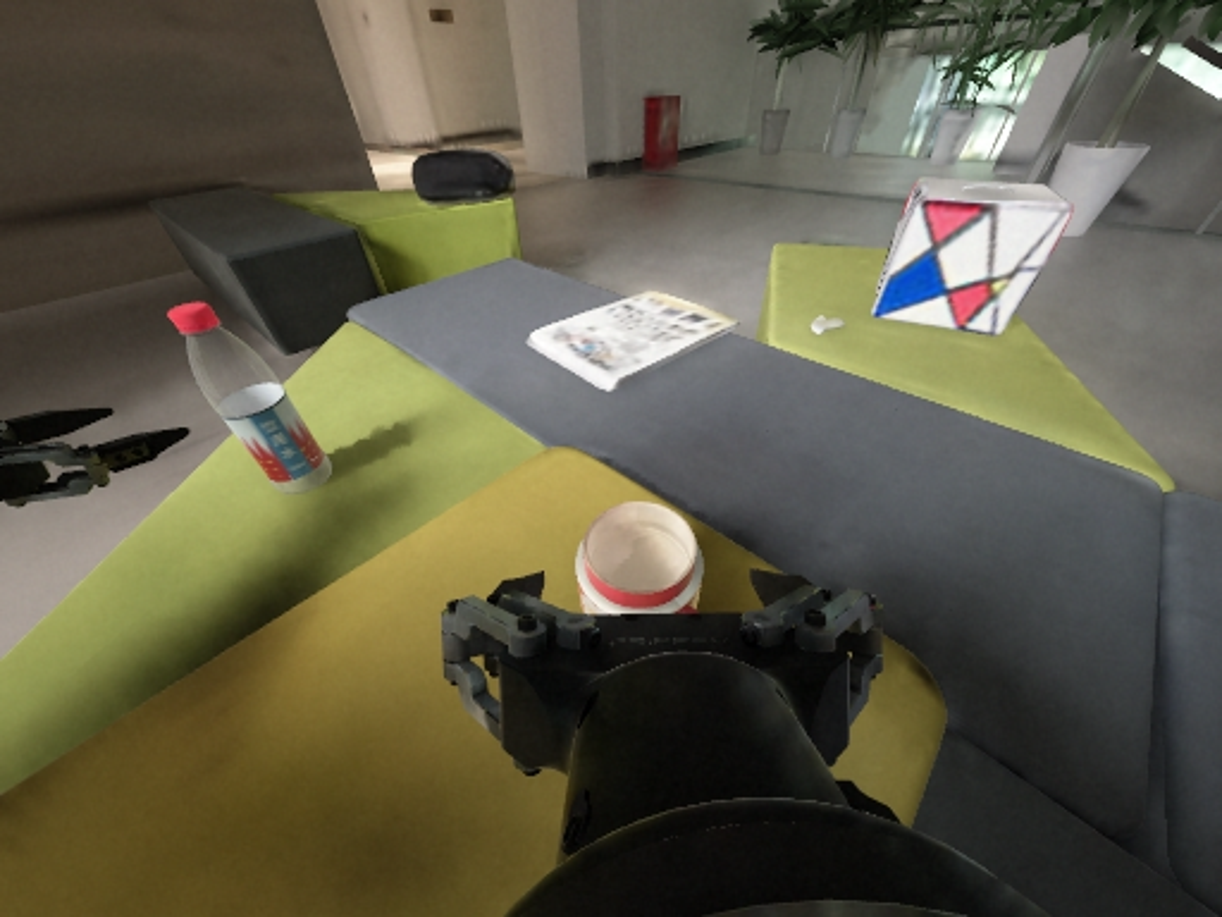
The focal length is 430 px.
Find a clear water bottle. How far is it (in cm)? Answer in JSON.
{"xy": [273, 411], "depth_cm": 46.9}
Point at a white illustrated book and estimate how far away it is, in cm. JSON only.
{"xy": [612, 342], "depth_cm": 78.9}
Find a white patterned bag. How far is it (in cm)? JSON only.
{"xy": [934, 251], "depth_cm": 74.2}
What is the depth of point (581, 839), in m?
0.06
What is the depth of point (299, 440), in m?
0.50
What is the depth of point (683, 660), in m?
0.09
